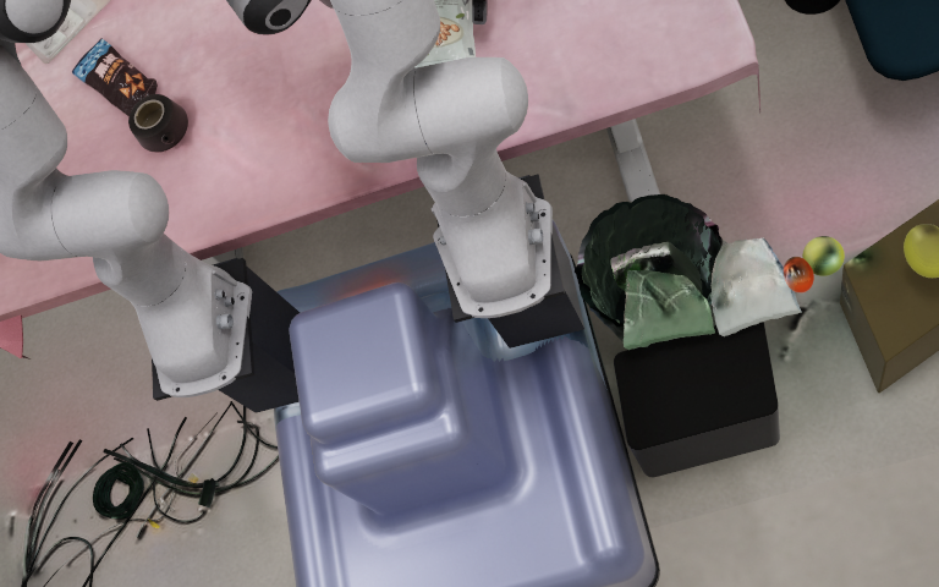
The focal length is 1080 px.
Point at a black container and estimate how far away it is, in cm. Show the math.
Pixel: (150, 124)
Edge pixels: (138, 102), (178, 142)
Apparent span = sqrt((178 - 138)**2 + (142 - 102)**2) = 57 px
Actual span ~ 9.9 cm
Depth = focal length * actual span / apparent span = 1080 * 9.9 / 57 = 187.6 cm
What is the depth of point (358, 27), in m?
1.207
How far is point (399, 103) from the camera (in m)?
1.303
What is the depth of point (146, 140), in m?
1.863
